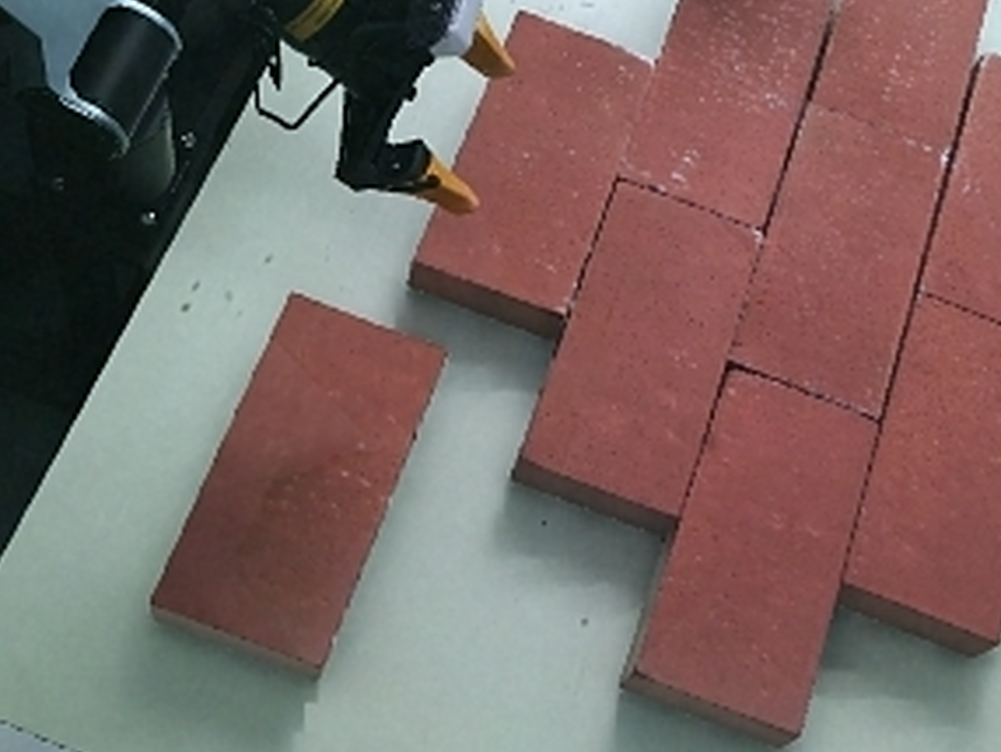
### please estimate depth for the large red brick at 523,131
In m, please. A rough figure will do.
1.3 meters

